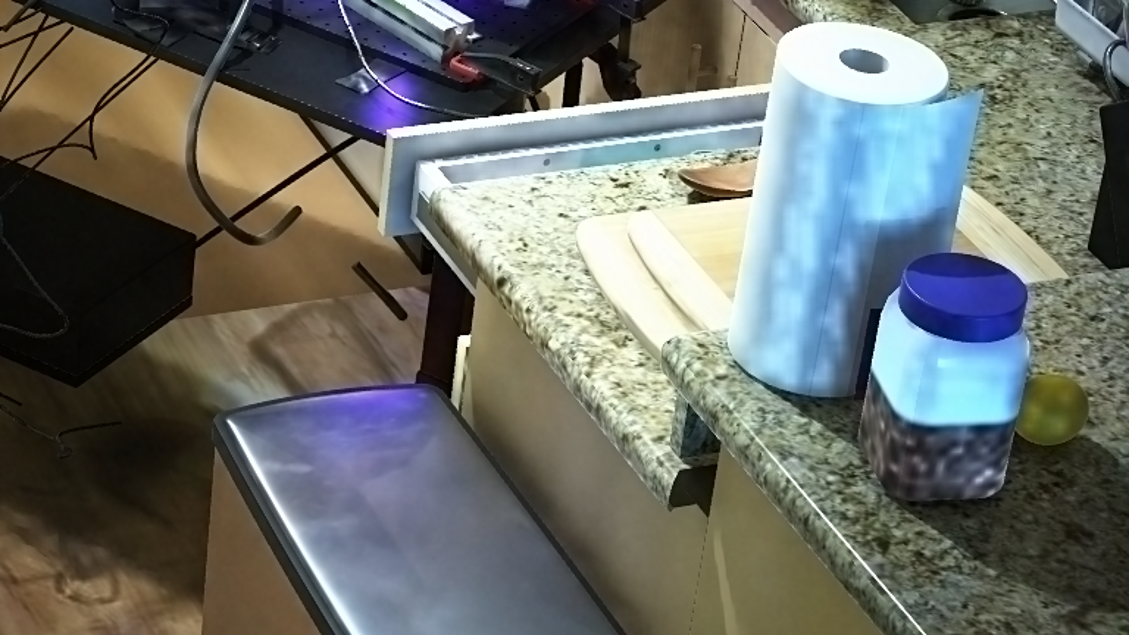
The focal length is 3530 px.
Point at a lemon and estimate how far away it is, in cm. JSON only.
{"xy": [1044, 412], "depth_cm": 288.9}
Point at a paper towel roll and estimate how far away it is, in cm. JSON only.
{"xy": [826, 246], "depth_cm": 287.0}
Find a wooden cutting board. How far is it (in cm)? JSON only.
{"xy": [619, 291], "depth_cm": 325.6}
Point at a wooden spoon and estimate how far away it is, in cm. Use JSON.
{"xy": [744, 178], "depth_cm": 348.0}
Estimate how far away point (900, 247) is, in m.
2.886
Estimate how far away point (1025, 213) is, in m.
3.508
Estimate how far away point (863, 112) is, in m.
2.804
